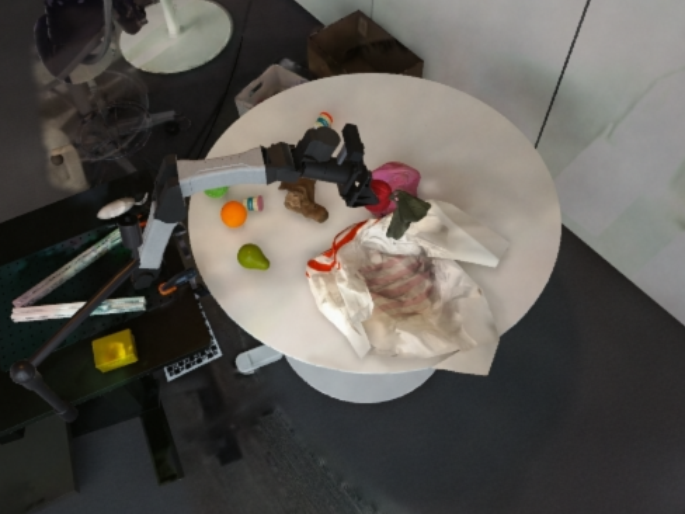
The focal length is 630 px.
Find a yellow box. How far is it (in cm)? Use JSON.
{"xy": [108, 353], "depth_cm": 147.0}
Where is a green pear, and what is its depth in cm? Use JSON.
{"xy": [256, 261], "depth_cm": 161.6}
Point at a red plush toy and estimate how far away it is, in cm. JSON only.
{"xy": [419, 209], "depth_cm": 139.8}
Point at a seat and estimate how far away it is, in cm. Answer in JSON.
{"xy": [58, 61], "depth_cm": 234.4}
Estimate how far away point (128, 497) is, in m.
2.124
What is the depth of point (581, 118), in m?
2.171
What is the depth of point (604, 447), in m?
2.086
